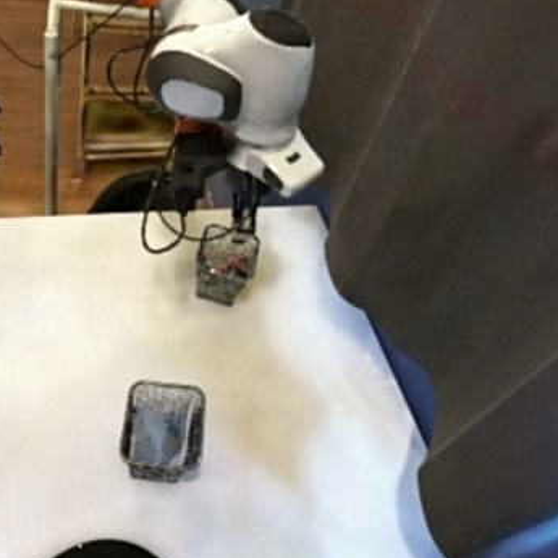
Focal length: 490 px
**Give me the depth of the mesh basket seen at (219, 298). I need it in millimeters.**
850 mm

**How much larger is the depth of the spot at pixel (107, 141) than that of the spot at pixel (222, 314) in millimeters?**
1151 mm

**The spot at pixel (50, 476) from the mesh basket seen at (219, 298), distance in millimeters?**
346 mm

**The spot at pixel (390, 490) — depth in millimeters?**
785 mm

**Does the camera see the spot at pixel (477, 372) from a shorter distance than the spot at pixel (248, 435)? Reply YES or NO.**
YES

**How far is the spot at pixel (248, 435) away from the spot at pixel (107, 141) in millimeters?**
1660 mm

